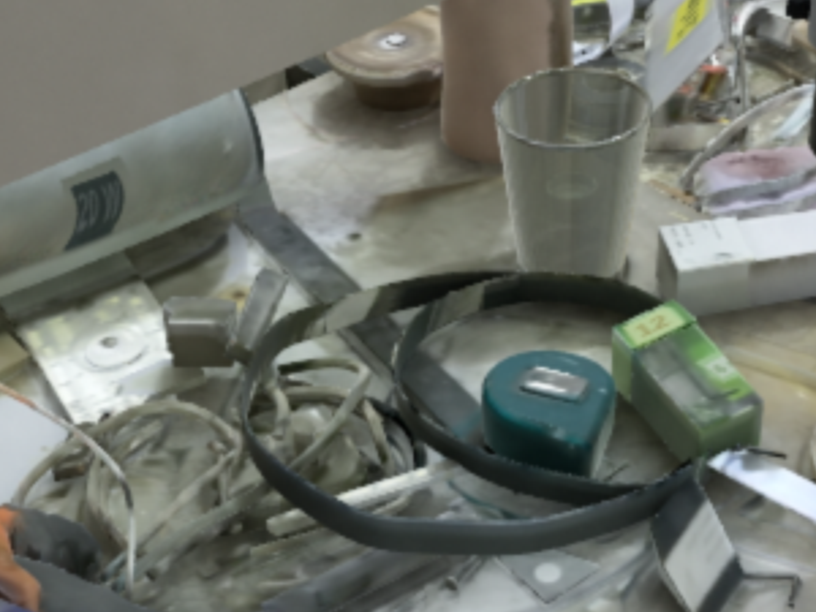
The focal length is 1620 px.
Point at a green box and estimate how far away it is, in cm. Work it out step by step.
Location: (703, 379)
Opposite edges: (655, 429), (732, 364)
Span in the image = sqrt((732 - 655)**2 + (429 - 364)**2) = 101 px
Real span ~ 4.7 cm
Distance = focal length * real span / span in the image = 1620 * 4.7 / 101 = 75.4 cm
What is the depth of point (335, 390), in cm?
78.8
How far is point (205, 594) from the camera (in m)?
0.738
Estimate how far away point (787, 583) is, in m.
0.706
